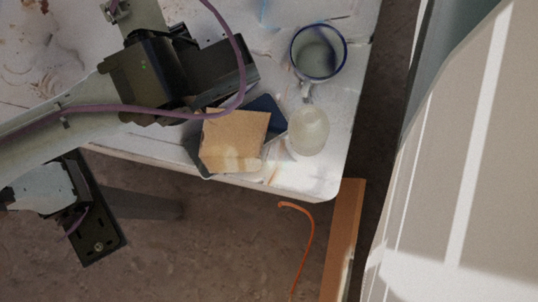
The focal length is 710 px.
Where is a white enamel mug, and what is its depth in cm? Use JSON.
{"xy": [309, 53], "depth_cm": 116.7}
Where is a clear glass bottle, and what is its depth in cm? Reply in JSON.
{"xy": [309, 125], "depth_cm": 91.2}
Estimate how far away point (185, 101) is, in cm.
70.7
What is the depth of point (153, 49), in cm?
68.6
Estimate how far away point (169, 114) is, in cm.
67.7
